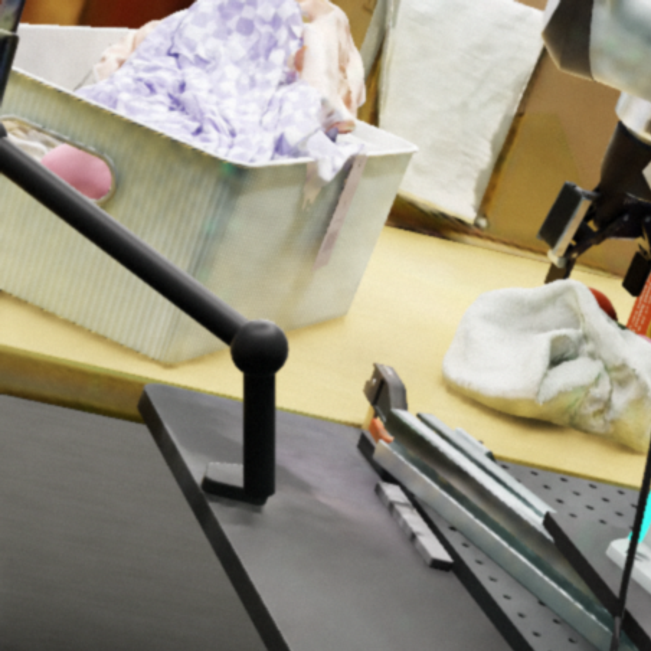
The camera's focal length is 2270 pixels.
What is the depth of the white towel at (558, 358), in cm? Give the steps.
Actual size ~ 12.4 cm
Edge pixels: (541, 418), (580, 282)
Size in pixels = sqrt((580 - 541)**2 + (418 - 282)**2) = 141 px
Distance = focal length * actual size / size in pixels = 2270 * 12.4 / 141 = 199.6 cm
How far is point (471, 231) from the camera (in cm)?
248.5
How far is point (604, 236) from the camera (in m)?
2.030
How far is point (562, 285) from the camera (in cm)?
192.5
